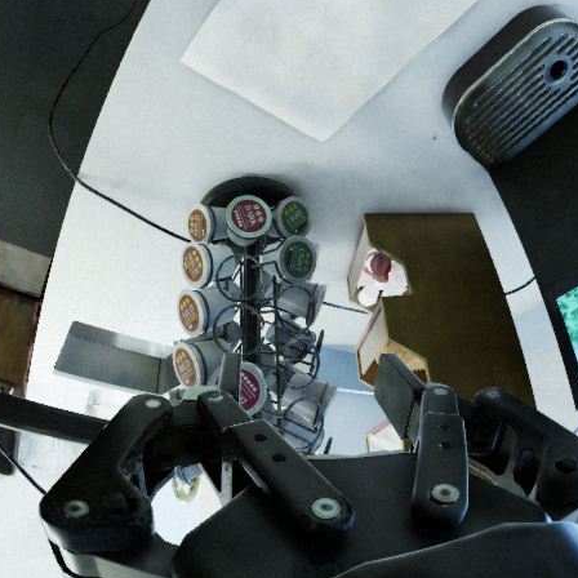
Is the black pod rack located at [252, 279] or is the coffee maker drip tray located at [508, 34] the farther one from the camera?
The black pod rack, I'd say.
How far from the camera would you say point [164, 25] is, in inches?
Depth: 11.2 in.
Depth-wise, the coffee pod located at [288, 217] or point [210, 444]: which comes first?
Point [210, 444].
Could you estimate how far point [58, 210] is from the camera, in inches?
Its depth is about 66.4 in.
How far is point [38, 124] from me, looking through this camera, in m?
I'd estimate 1.238 m.
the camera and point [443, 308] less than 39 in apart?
yes
